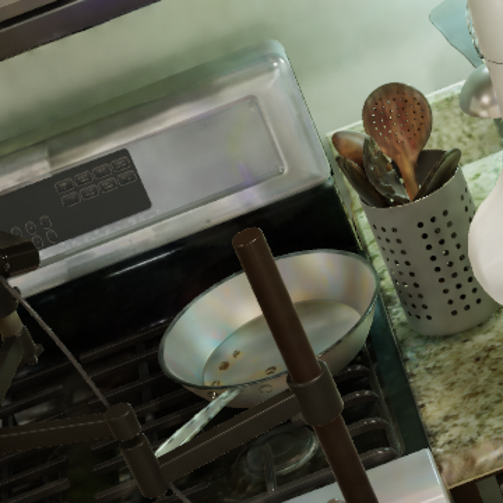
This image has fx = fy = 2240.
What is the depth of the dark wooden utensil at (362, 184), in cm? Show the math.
True size ≈ 7.0 cm
Opposite edges: (341, 156), (379, 206)
Apparent size = sqrt((379 - 341)^2 + (206 - 156)^2) = 63 px
Distance = focal length * true size / apparent size = 2240 * 7.0 / 63 = 248.9 cm
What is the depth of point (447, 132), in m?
2.855
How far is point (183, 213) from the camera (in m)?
2.678
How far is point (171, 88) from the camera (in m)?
2.651
